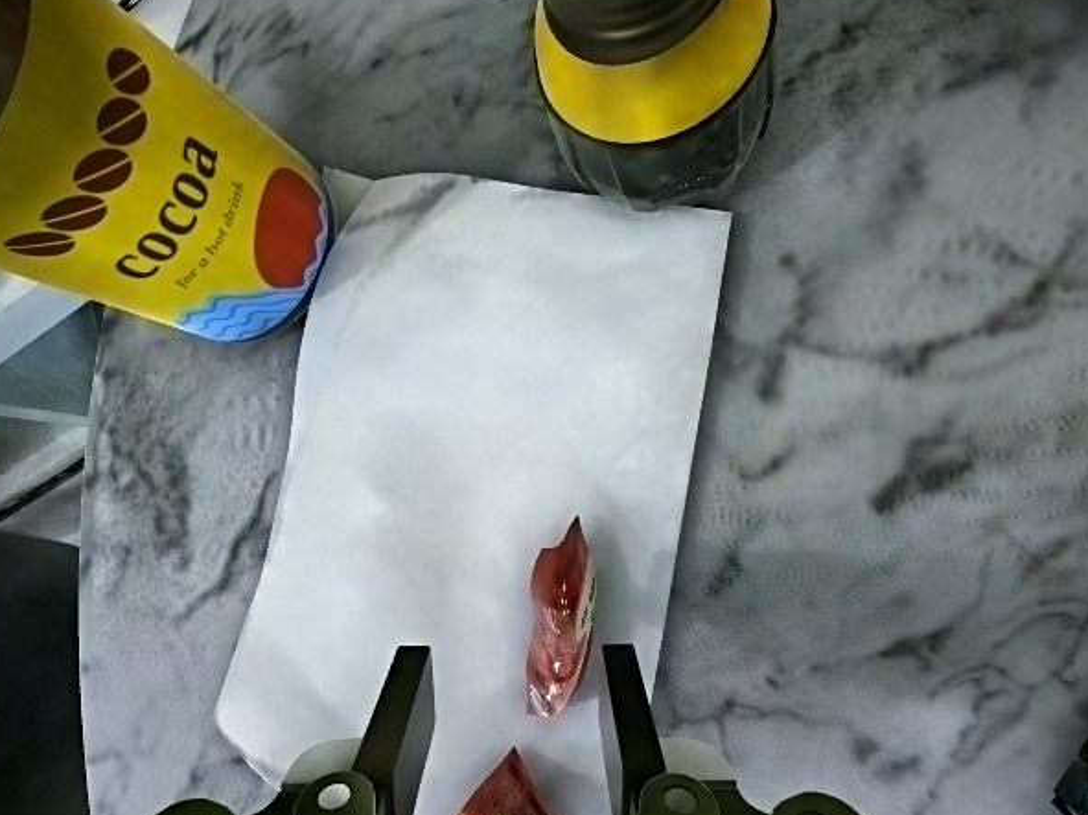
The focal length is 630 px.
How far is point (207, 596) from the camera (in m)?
0.246
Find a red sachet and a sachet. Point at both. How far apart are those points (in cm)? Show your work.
Red sachet: at (573, 573), depth: about 18.0 cm
Sachet: at (505, 803), depth: about 18.1 cm
Difference across the image: about 7.0 cm
Depth difference = 18.1 - 18.0 = 0.1 cm
Straight-line distance = sqrt(difference across the image^2 + depth difference^2) = sqrt(7.0^2 + 0.1^2) = 7.0 cm
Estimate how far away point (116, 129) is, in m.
0.155
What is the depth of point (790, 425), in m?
0.187
